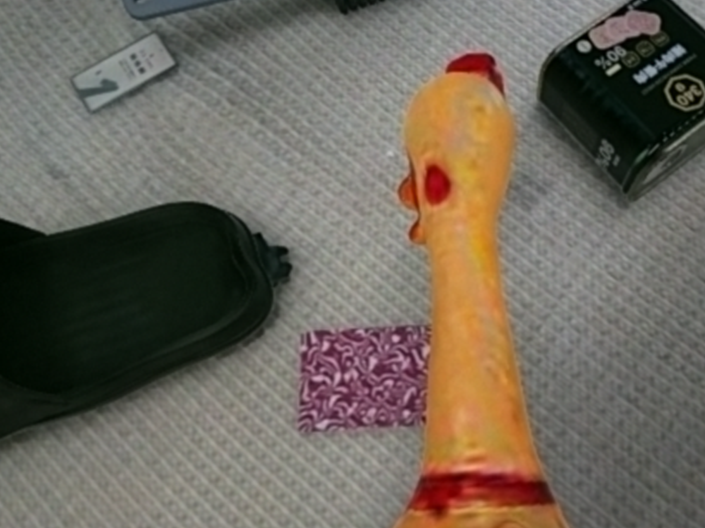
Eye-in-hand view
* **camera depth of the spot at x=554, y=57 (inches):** 11
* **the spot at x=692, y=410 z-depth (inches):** 9
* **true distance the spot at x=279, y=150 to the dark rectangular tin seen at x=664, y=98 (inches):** 9
